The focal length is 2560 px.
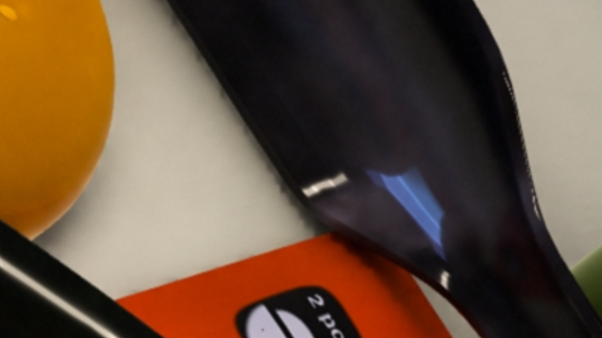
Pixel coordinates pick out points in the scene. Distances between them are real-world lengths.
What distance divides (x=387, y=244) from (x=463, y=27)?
0.033 meters

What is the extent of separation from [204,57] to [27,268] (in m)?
0.132

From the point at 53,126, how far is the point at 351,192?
6.6 cm

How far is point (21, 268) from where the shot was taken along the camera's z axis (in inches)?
9.97

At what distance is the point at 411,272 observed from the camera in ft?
1.209

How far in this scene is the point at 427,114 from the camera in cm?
37.4

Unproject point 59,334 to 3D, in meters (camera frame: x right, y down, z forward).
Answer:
(-0.024, 0.017, 0.255)

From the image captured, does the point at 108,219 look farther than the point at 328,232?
No

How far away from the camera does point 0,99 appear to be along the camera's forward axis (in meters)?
0.317

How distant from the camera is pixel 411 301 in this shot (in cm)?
37.6

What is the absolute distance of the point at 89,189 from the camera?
348 mm

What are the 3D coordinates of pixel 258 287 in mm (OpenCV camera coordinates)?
(-6, 16, 353)

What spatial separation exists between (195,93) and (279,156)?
0.015 metres

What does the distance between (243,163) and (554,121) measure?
0.085 m

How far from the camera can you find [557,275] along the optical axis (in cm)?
35.7

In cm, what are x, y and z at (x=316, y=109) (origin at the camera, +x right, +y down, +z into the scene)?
(0.2, -0.9, 38.0)

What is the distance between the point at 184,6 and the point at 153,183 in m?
0.037

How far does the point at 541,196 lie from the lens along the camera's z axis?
1.393 ft

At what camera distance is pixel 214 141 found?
1.226 ft
